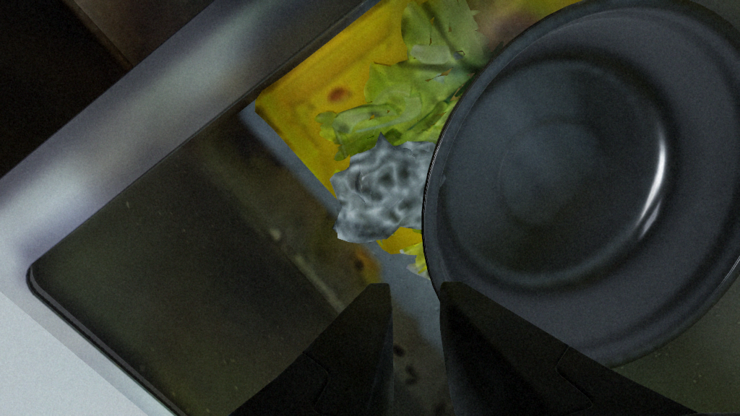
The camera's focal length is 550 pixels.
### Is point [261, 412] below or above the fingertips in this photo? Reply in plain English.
In the photo, point [261, 412] is below the fingertips.

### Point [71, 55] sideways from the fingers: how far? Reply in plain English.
For point [71, 55]: 0.170 m to the left.

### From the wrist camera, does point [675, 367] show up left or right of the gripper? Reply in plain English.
Going by the photo, right.

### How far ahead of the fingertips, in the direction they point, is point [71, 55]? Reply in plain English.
About 0.215 m.

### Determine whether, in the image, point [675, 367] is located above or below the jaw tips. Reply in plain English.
Point [675, 367] appears below the jaw tips in the image.

